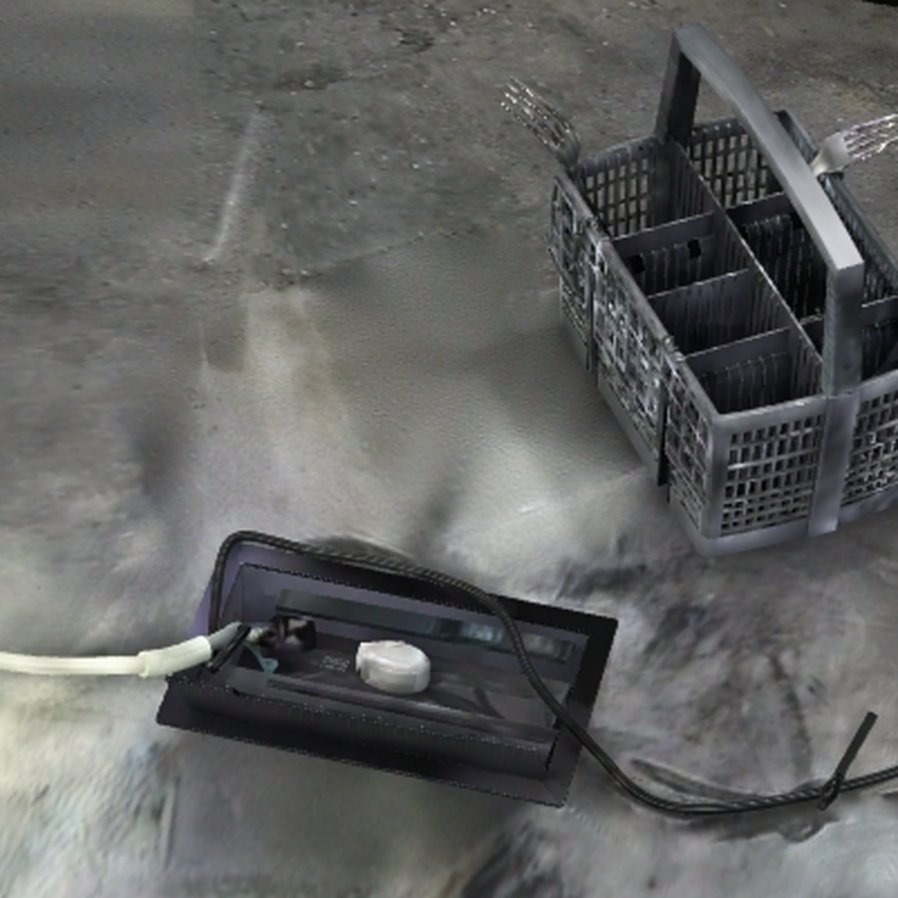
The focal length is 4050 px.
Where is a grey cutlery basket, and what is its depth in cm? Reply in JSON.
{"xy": [706, 404], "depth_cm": 220.1}
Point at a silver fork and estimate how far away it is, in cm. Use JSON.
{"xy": [567, 160], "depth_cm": 230.7}
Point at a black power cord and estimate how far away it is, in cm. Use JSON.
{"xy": [838, 787], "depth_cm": 217.2}
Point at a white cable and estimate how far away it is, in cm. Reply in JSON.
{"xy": [189, 655], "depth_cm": 219.7}
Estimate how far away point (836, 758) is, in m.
2.196
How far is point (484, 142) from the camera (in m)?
2.512
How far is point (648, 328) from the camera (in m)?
2.245
